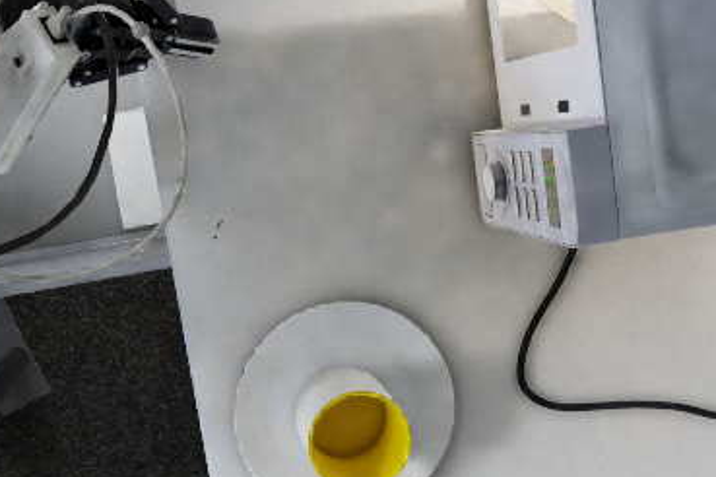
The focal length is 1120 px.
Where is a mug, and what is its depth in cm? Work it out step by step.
Pixel: (371, 456)
Endpoints: (310, 459), (407, 420)
Span in the image = sqrt((407 - 310)^2 + (459 - 420)^2) = 105 px
Actual span ≈ 8.5 cm
Distance = focal length * actual span / span in the image = 1120 * 8.5 / 105 = 90.7 cm
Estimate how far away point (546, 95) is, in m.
0.83
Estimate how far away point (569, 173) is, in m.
0.72
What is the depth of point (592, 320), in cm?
99.7
